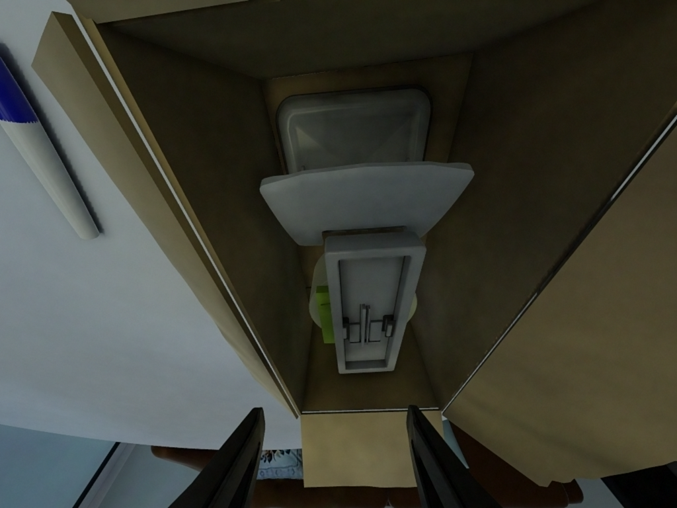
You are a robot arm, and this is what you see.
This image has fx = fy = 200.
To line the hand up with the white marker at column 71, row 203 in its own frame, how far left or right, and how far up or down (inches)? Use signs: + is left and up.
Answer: 8.7, 3.8
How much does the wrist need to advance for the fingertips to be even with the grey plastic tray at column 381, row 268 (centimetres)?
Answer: 5.5
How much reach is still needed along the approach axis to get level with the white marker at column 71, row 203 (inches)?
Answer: 4.0
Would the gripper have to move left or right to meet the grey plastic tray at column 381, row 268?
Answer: right
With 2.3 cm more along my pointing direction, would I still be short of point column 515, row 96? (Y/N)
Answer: Y
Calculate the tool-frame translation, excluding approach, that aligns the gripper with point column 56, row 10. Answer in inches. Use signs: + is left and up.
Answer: 6.1, 7.9
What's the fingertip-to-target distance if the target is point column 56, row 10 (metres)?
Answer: 0.266
